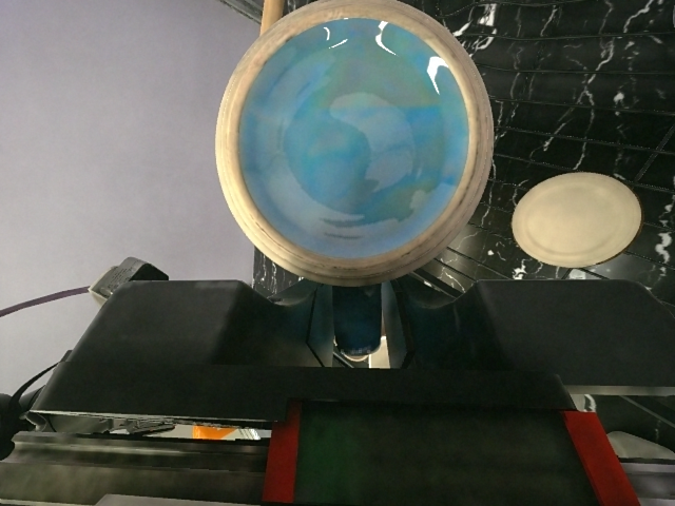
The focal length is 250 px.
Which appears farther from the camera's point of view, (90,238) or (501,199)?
(90,238)

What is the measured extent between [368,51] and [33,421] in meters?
0.287

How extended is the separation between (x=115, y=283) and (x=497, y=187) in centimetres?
41.6

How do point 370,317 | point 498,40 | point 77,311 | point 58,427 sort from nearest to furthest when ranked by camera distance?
1. point 370,317
2. point 58,427
3. point 498,40
4. point 77,311

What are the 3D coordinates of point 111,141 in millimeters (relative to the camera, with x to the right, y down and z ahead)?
(-463, -228, 511)

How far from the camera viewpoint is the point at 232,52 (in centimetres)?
61.1

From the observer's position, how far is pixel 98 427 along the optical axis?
0.197 m

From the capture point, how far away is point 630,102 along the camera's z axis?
219mm

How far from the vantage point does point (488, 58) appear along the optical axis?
0.289 meters

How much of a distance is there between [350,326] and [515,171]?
0.296 m

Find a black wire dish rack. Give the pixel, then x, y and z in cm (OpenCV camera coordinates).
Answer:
(648, 163), at (24.9, -7.2, 20.0)

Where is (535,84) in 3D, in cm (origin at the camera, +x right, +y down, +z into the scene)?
(20.8, -17.7, 26.3)

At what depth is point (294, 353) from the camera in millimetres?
63

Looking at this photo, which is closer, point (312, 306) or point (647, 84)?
point (312, 306)

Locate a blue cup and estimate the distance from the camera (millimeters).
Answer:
[322,102], 73 millimeters

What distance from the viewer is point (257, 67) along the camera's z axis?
68 millimetres

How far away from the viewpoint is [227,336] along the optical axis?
0.033 metres

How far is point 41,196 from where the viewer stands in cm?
46.8

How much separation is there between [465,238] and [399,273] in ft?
0.948
